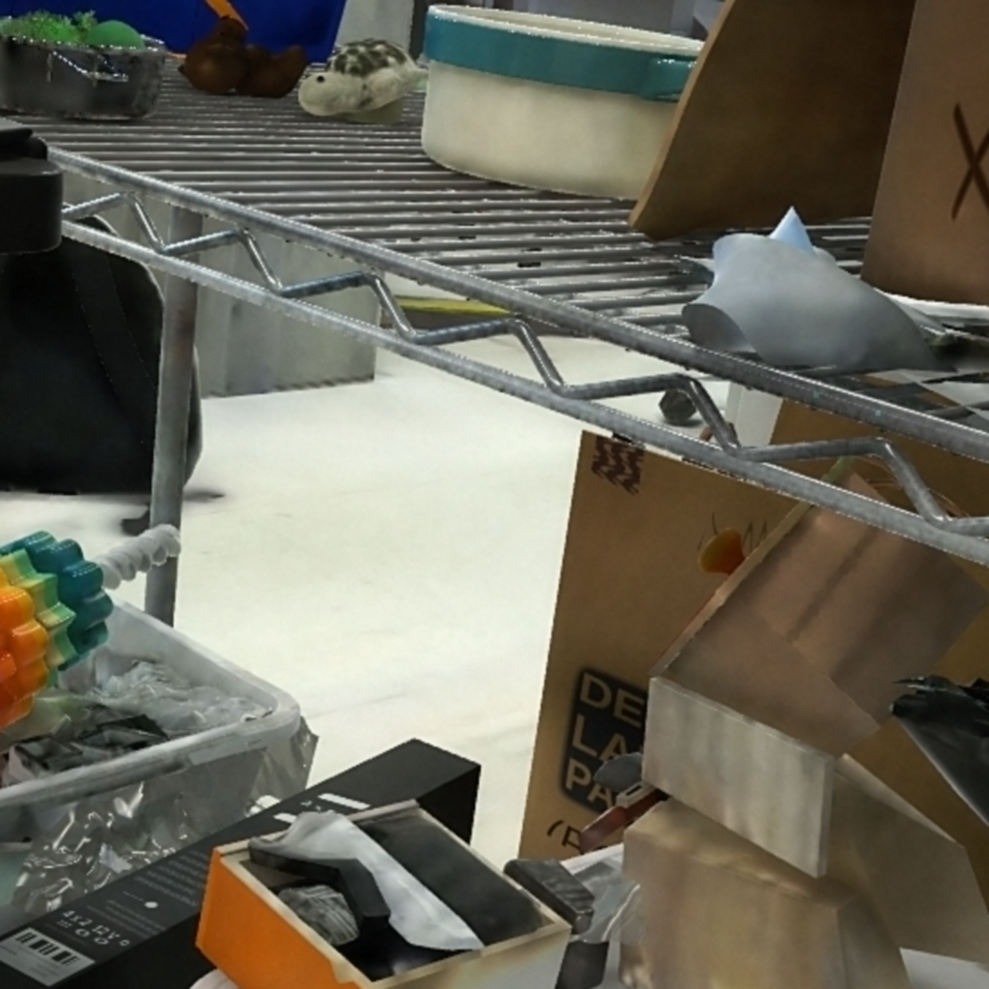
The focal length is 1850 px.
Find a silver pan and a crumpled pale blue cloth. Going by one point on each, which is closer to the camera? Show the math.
Silver pan: pixel (82, 85), depth ≈ 75.0 cm
Crumpled pale blue cloth: pixel (785, 290), depth ≈ 45.5 cm
Compare the depths: 45.5 < 75.0
Closer to the camera: crumpled pale blue cloth
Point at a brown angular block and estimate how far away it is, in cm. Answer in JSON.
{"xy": [814, 910], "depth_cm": 91.7}
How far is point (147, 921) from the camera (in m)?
1.09
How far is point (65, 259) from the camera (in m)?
2.51
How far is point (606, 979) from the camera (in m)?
1.01
